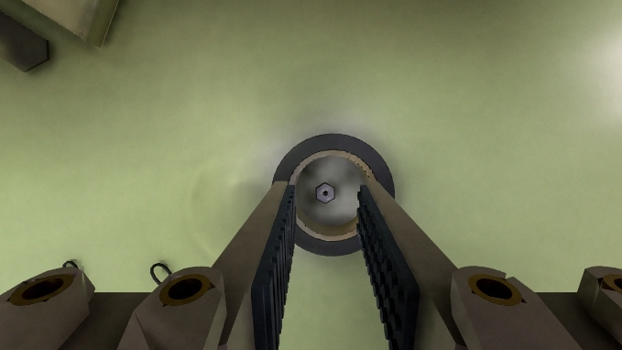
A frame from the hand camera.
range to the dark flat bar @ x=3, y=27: 14.2 cm
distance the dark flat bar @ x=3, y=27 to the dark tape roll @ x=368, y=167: 19.4 cm
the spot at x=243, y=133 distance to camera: 14.5 cm
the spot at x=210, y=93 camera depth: 14.4 cm
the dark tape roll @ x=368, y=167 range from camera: 12.6 cm
